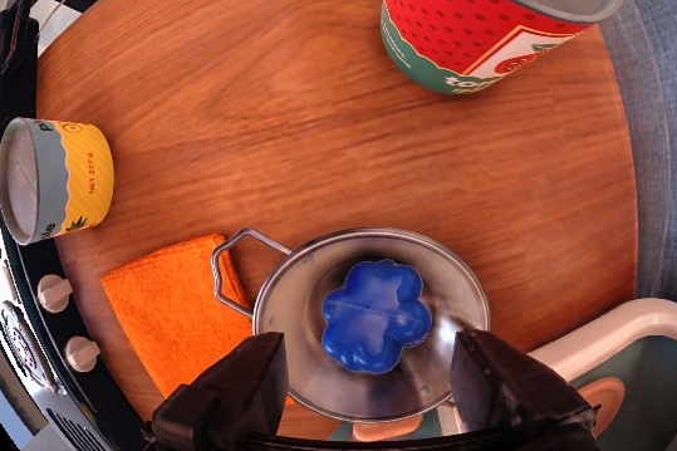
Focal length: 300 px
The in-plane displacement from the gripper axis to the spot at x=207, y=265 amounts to 76 millimeters left and 20 millimeters up.
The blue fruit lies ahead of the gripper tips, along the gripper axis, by 13 millimeters.
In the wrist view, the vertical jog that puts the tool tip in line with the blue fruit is 8 millimeters up.
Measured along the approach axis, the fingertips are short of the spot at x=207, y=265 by 42 millimeters.
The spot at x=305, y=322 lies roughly 55 millimeters from the fingertips.
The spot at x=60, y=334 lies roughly 219 millimeters from the fingertips.
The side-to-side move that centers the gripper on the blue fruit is 6 millimeters right.
